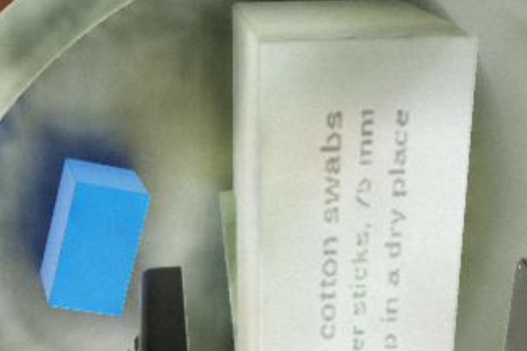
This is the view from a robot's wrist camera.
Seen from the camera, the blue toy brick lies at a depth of 20.7 centimeters.
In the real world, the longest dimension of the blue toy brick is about 3.2 centimeters.
